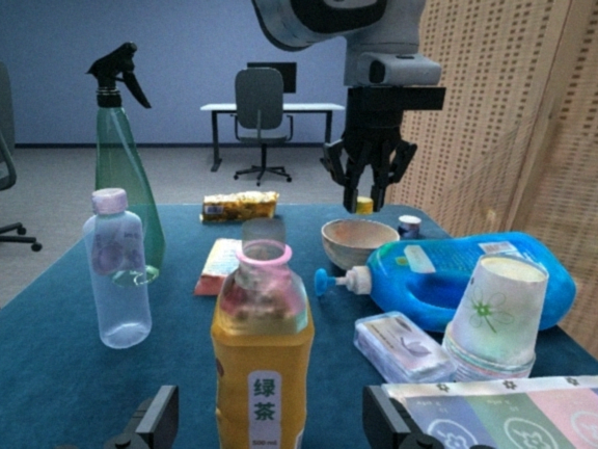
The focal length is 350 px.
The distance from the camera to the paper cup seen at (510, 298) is 29.8 cm.
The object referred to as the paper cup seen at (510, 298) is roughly 10.6 cm long.
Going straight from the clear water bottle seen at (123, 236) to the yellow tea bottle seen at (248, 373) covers 20.1 cm.
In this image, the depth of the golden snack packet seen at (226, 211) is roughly 72.9 cm.
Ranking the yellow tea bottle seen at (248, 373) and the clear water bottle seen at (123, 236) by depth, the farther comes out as the clear water bottle.
